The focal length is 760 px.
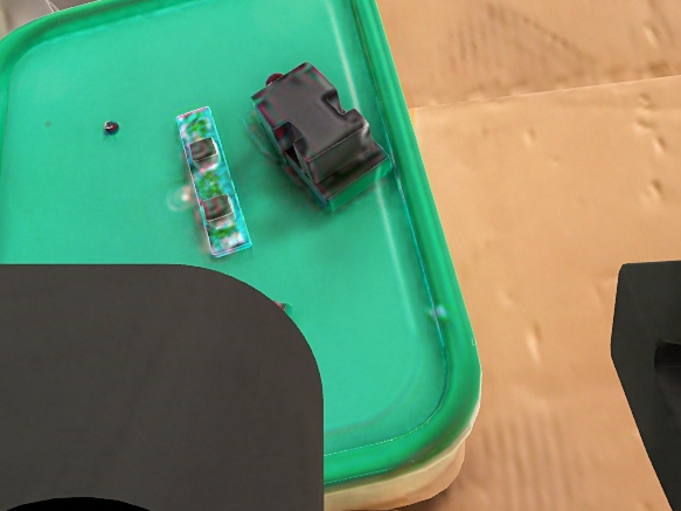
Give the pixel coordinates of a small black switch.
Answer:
(291,104)

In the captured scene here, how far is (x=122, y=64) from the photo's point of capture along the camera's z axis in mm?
270

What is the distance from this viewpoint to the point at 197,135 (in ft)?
0.804

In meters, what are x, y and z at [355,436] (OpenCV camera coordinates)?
(0.004, 0.045, 0.192)

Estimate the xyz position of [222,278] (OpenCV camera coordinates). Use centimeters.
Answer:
(-0.5, 0.1, 2.9)

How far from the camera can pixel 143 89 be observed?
0.860ft

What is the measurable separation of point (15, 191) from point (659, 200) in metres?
0.230

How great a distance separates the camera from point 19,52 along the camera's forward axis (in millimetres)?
281

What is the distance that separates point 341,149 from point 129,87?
0.093m

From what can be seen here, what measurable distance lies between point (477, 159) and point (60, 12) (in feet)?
0.561

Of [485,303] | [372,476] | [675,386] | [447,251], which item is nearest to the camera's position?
[675,386]

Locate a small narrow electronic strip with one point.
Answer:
(216, 222)

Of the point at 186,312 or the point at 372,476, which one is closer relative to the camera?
the point at 186,312

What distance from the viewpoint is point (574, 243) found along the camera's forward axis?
0.934 feet

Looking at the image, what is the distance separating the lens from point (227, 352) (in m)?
0.024

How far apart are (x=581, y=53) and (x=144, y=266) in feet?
1.071

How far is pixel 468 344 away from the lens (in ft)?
0.633

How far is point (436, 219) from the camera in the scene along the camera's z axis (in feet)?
0.695

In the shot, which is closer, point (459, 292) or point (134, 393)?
point (134, 393)
